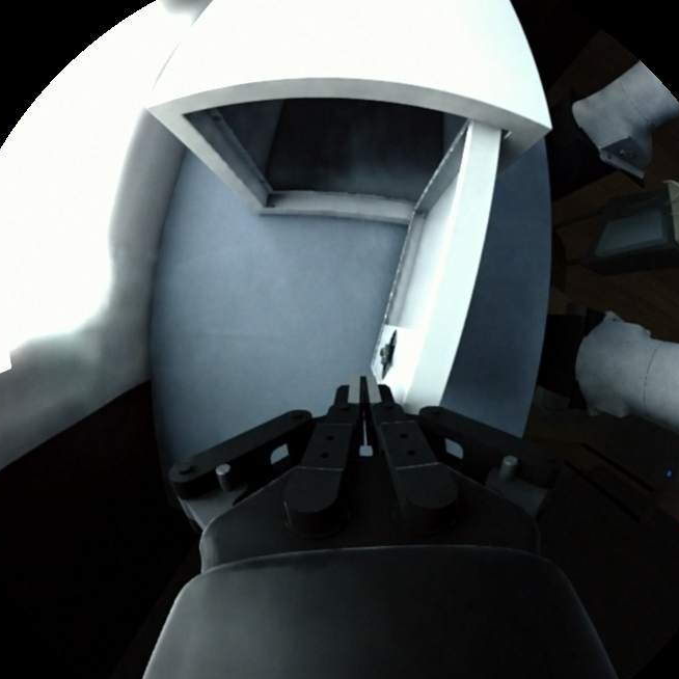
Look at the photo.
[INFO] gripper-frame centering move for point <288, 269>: Left by 93mm / up by 74mm.
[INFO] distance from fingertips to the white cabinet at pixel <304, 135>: 389mm.
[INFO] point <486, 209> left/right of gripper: Right.
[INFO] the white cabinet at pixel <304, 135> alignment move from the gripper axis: Left by 78mm / up by 280mm.
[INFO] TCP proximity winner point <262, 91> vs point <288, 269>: Point <262, 91>.
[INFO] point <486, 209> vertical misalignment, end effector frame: Up by 104mm.
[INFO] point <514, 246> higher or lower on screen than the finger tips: Higher.
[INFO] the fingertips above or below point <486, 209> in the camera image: Below.
